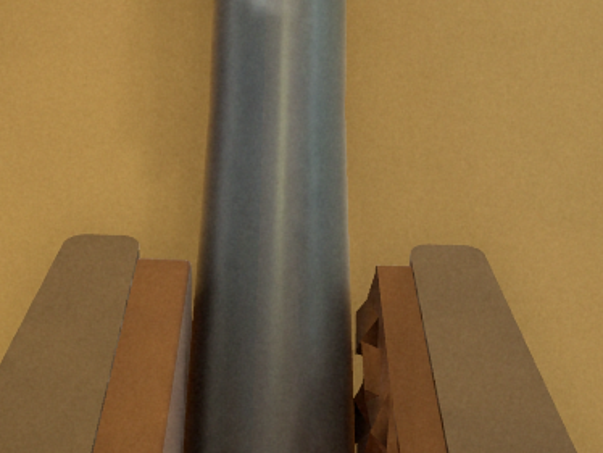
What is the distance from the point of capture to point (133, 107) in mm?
129

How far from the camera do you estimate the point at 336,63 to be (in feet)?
0.23

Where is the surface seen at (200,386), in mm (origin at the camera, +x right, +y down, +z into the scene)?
(-6, 9, 64)

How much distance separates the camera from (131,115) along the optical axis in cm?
12.8

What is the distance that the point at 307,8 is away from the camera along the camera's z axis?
7.1 centimetres

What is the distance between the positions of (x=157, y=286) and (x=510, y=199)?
2.82 inches

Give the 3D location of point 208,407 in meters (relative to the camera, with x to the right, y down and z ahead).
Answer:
(-0.005, 0.010, 0.063)

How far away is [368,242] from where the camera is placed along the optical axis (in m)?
0.12

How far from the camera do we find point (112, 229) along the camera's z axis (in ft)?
0.41

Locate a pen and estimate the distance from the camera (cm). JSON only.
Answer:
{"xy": [289, 302], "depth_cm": 6.4}

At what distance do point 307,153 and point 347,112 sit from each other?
0.207ft

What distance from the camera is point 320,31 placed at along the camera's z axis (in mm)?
71

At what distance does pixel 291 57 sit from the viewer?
69 mm

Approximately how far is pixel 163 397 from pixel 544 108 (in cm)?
8.7
